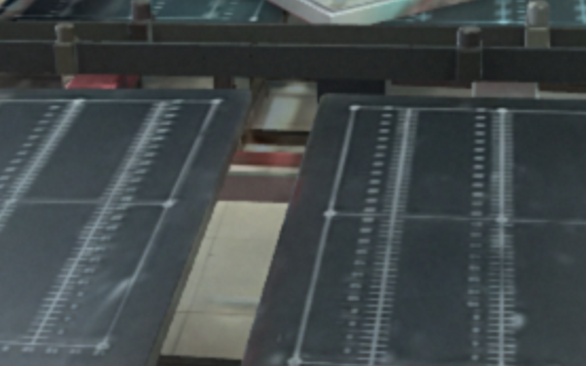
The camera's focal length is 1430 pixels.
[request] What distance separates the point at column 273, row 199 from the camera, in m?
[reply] 1.58 m
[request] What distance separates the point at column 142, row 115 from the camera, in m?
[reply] 1.58 m
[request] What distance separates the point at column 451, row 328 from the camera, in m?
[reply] 1.18 m
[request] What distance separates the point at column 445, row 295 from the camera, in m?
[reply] 1.23 m
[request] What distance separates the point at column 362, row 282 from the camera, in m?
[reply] 1.25 m
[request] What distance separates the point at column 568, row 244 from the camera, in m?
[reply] 1.30 m
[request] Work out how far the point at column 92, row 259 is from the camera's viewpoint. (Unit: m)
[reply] 1.29 m
